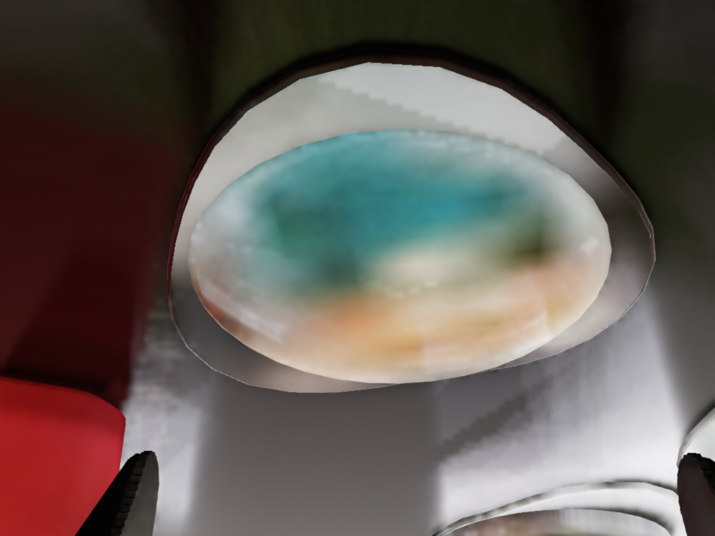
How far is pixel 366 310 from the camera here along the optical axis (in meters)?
0.109

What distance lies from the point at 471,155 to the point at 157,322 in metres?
0.056

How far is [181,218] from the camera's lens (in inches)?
3.89

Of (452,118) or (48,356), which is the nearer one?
(452,118)

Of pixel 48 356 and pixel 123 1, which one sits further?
pixel 48 356

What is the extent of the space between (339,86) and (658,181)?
1.58 inches

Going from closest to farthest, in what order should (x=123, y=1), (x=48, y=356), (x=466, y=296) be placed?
1. (x=123, y=1)
2. (x=466, y=296)
3. (x=48, y=356)

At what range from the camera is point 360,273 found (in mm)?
102

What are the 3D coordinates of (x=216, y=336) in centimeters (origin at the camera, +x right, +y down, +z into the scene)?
(-2.1, 1.0, 12.0)

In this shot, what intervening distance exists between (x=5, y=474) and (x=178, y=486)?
0.054 metres

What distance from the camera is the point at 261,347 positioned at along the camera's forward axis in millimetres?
120

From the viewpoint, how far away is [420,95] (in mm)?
83

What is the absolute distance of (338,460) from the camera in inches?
6.31

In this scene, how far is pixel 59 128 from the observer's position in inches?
3.52

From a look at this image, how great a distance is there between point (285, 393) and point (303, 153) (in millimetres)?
60

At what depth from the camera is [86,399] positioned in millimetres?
133

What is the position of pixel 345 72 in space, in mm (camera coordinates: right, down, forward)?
(-1, -19, 81)
